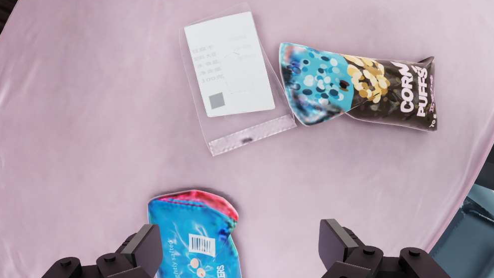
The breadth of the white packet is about 3.6 inches.
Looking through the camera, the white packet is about 10.6 inches away.
